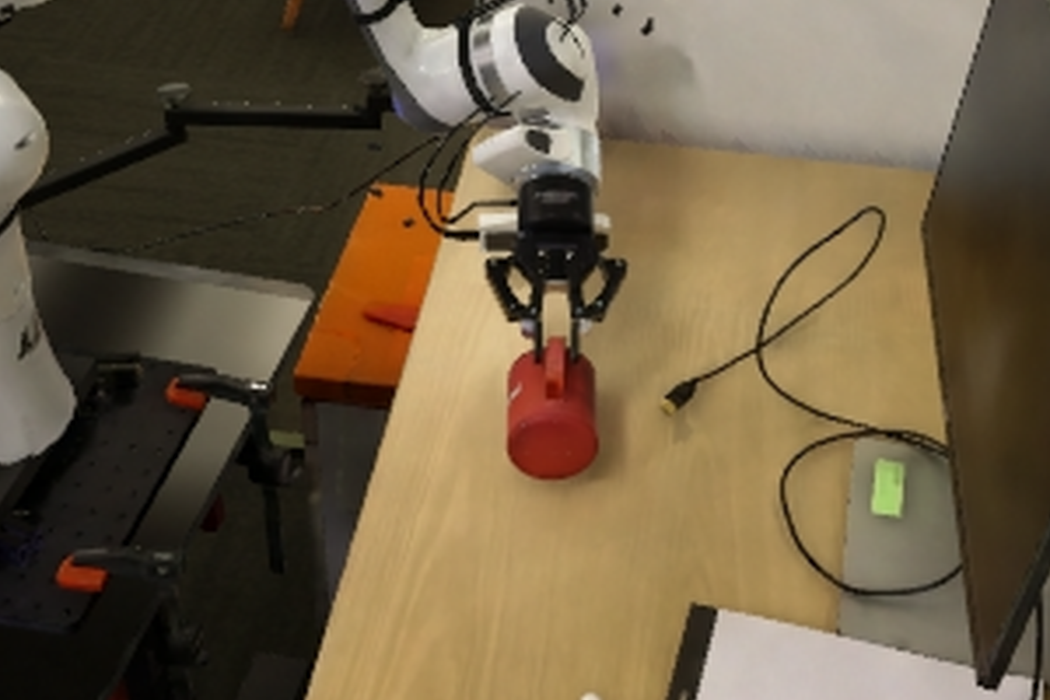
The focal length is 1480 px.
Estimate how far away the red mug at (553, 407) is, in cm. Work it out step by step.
True span ~ 13.1 cm
Endpoints: (553, 336), (553, 479)
Span in the image = 479 - 336 = 143 px
Distance from the camera = focal length * true span / span in the image = 1480 * 13.1 / 143 = 135.6 cm
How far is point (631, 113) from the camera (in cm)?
186.2
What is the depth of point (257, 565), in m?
2.168
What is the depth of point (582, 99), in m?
1.455
